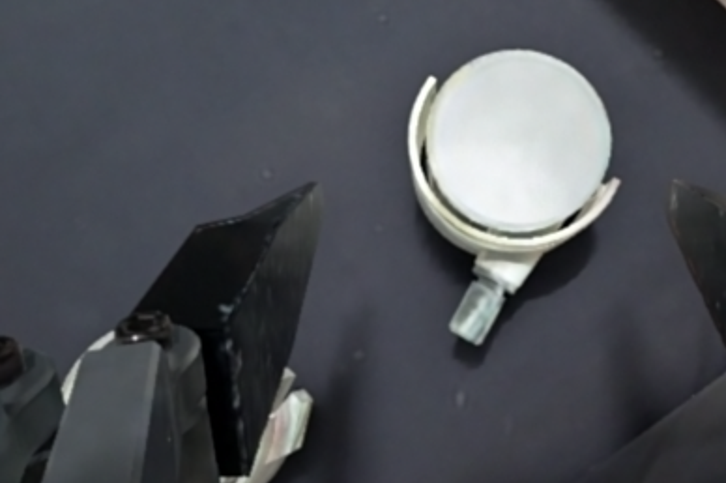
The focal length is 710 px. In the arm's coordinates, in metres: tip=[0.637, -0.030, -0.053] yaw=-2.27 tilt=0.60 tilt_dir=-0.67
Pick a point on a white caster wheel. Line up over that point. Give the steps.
White caster wheel: at (500, 145)
Going straight down, the gripper lands at: (486, 213)
Gap right in the picture ~ 0.004 m
Gap up in the picture ~ 0.015 m
Picture right, in the arm's axes = (cos(yaw), sin(yaw)) = (cos(-2.27), sin(-2.27)) = (-0.644, -0.765)
Picture up, in the arm's axes = (-sin(yaw), cos(yaw)) = (0.765, -0.644)
Move = gap right * picture right + gap up * picture up = 0.004 * (-0.644, -0.765) + 0.015 * (0.765, -0.644) = (0.009, -0.013) m
Goal = tip + move = (0.637, -0.030) + (0.009, -0.013) = (0.646, -0.043) m
Length of the move = sqrt(0.009**2 + (-0.013)**2) = 0.016 m
Lined up to begin with (within 0.02 m)? 0.016 < 0.02, so yes
